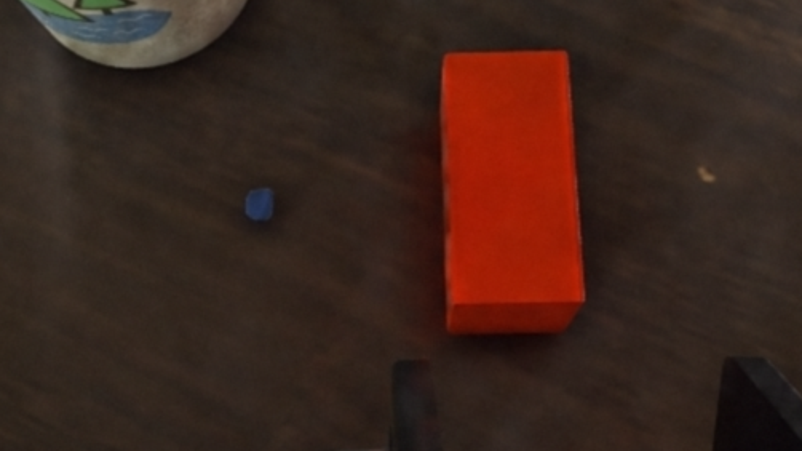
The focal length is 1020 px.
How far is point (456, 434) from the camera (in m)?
0.237
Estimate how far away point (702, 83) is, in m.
0.260
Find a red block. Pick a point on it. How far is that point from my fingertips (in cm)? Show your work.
Where the fingertips would meet: at (571, 404), depth ≈ 17.1 cm
Red block: at (497, 183), depth ≈ 22.3 cm
Forward = object depth - fingertip depth = 22.3 - 17.1 = 5.2 cm
Right of the fingertips ≈ -0.6 cm
Down from the fingertips ≈ -4.1 cm
Distance = sqrt(forward^2 + right^2 + down^2) = sqrt(5.2^2 + (-0.6)^2 + (-4.1)^2) = 6.6 cm
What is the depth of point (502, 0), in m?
0.268
